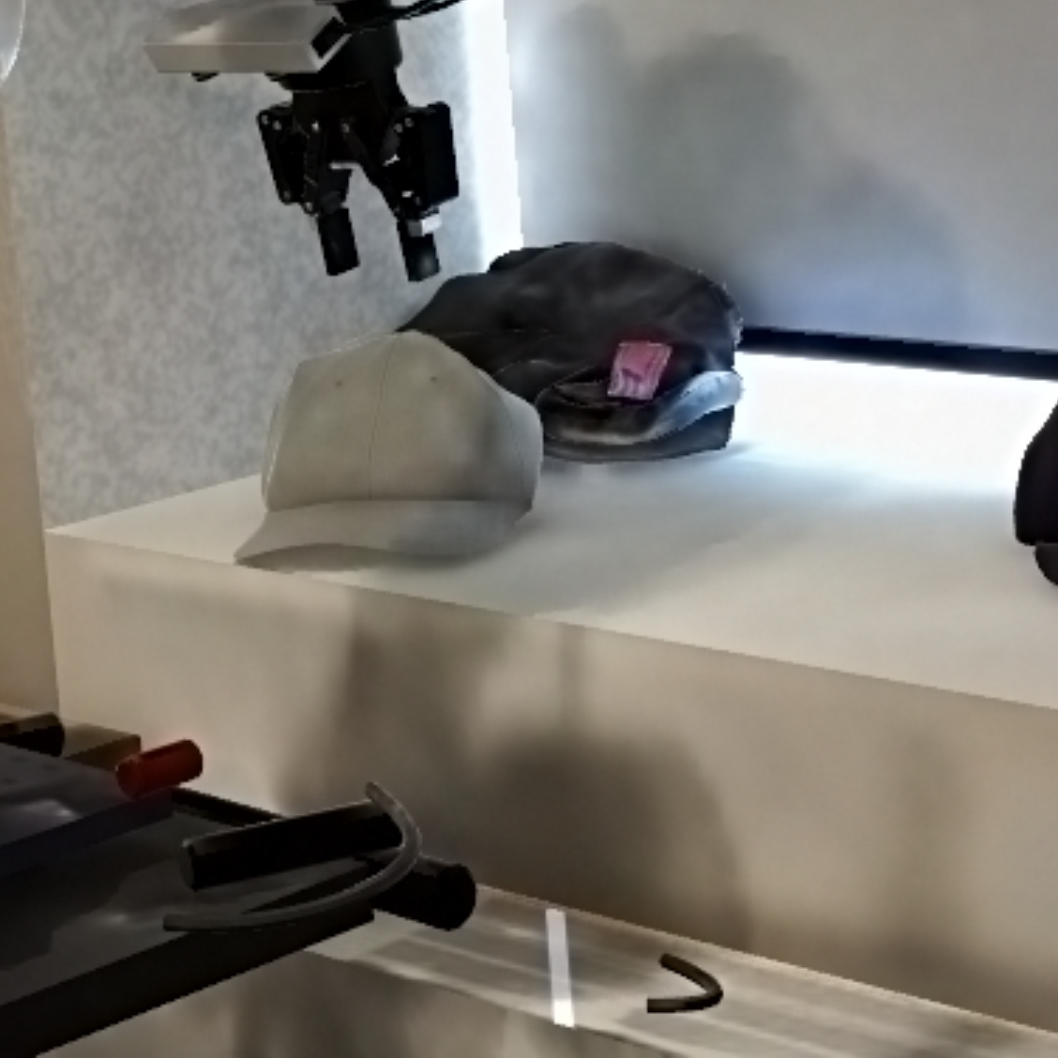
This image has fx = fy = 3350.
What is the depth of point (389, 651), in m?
1.81
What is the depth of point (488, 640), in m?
1.75
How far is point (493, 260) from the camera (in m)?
2.23
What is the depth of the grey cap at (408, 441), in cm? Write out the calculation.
Actual span ≈ 16.6 cm
Edge pixels: (268, 443), (543, 440)
Span in pixels = sqrt((543 - 268)^2 + (443 - 440)^2) = 275 px
Distance from the camera = focal length * actual span / span in pixels = 3350 * 16.6 / 275 = 202.2 cm
